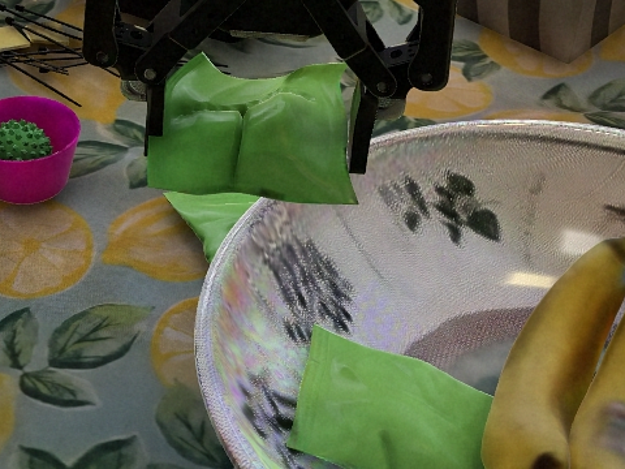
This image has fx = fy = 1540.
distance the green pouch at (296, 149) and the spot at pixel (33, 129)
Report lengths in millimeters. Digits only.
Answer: 210
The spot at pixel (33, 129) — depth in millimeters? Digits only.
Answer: 788
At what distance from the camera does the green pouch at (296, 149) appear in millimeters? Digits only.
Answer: 630
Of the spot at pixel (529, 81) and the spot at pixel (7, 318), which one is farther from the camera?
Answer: spot at pixel (529, 81)
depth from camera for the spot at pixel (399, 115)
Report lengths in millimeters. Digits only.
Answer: 637
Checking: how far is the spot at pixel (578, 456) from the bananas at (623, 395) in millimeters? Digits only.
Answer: 54
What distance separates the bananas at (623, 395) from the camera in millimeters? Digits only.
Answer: 657
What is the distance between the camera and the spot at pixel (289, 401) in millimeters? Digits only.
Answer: 647
